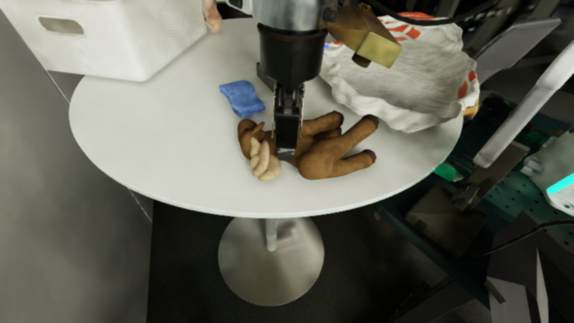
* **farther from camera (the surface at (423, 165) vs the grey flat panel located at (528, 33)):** The grey flat panel located at (528, 33).
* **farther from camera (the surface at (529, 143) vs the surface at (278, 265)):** The surface at (278, 265).
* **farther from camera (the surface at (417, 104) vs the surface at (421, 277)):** The surface at (421, 277).
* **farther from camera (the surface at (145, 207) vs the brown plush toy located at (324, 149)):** The surface at (145, 207).
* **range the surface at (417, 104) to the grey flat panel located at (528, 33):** 1.666 meters.
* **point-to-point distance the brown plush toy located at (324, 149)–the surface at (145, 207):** 1.451 meters.
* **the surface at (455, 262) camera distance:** 0.330 meters.
